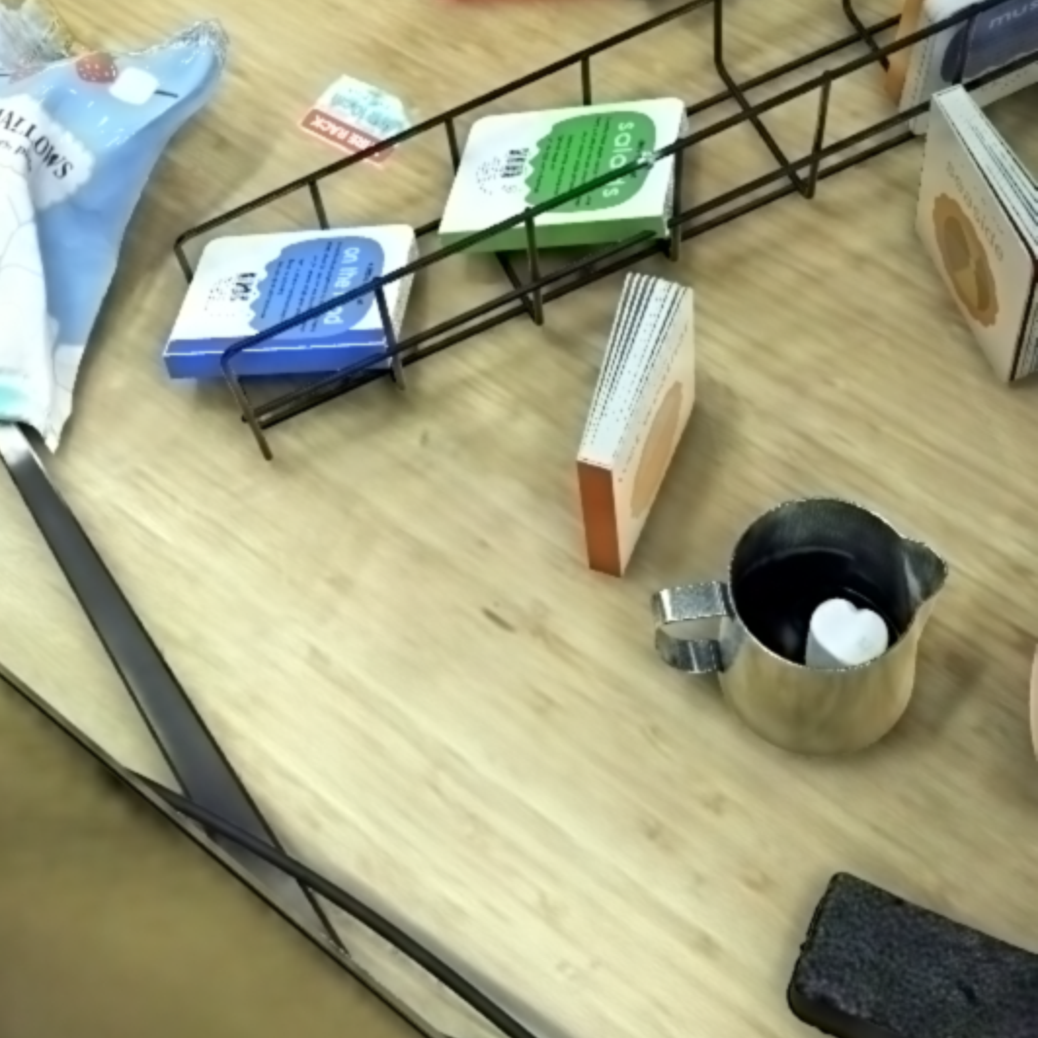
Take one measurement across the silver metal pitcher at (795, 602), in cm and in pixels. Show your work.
Actual span: about 9.0 cm
Opposite edges: (732, 552), (910, 694)
Span in the image = sqrt((910 - 732)^2 + (694 - 552)^2) = 228 px
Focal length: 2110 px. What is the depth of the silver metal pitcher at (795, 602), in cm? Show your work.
Distance = focal length * actual span / span in the image = 2110 * 9.0 / 228 = 83.3 cm
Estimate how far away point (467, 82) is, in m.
1.016
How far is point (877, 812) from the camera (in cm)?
80.6
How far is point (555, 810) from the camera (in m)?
0.828
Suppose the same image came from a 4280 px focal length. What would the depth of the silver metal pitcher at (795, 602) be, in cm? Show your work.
Distance = focal length * actual span / span in the image = 4280 * 9.0 / 228 = 168.9 cm
